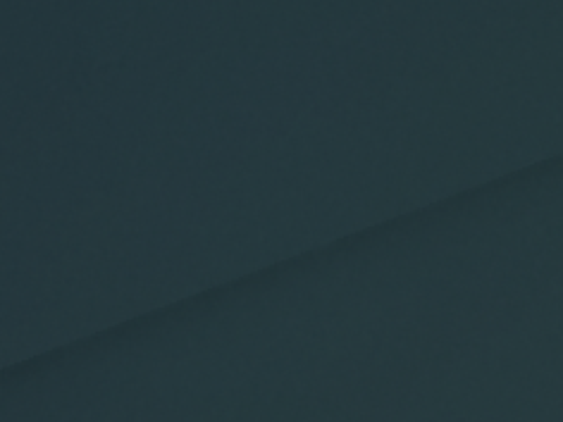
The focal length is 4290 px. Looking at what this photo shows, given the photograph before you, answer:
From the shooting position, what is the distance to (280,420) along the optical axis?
0.312 meters

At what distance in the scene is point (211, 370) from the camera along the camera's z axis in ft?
1.003

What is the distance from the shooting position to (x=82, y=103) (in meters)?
0.286

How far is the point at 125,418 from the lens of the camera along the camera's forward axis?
0.303 m

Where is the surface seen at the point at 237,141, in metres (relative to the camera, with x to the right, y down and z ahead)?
(-0.003, -0.005, 0.296)

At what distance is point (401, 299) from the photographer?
0.314 meters

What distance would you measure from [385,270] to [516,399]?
0.020 m

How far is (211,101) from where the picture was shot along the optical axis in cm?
29.2

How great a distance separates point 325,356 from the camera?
31.2 centimetres

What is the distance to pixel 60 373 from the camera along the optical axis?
297 millimetres

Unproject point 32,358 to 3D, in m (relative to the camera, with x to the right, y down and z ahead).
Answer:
(-0.017, 0.010, 0.295)

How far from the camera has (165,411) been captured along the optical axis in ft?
1.001

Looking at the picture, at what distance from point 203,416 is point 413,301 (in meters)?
0.019

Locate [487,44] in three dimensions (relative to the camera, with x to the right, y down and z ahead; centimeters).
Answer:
(1.5, -1.2, 30.5)
